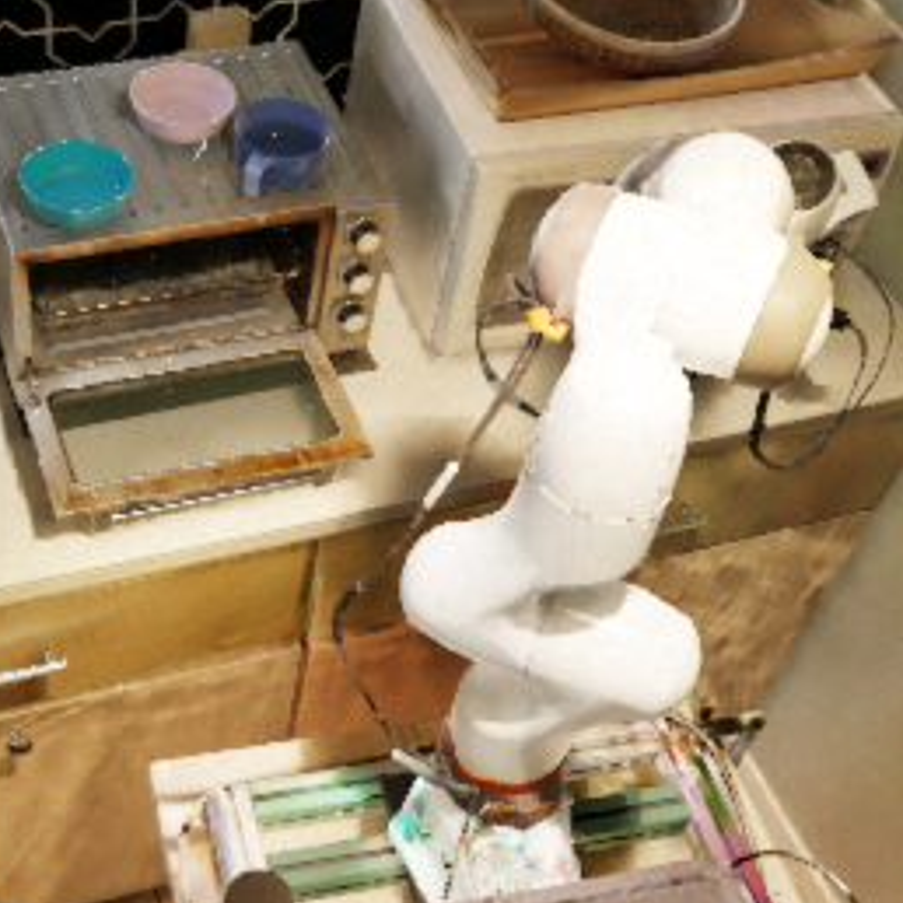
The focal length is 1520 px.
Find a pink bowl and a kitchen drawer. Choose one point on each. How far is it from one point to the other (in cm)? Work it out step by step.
Pink bowl: pixel (190, 113), depth ≈ 170.0 cm
Kitchen drawer: pixel (71, 635), depth ≈ 168.2 cm
Difference in the image plane ≈ 59.4 cm
Depth difference = 170.0 - 168.2 = 1.8 cm
Straight-line distance = √(difference in the image plane² + depth difference²) = √(59.4² + 1.8²) = 59.4 cm
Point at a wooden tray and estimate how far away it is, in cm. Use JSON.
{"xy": [498, 40], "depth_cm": 175.0}
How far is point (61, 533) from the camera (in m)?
1.618
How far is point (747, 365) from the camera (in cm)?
107.6
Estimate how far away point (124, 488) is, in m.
1.576
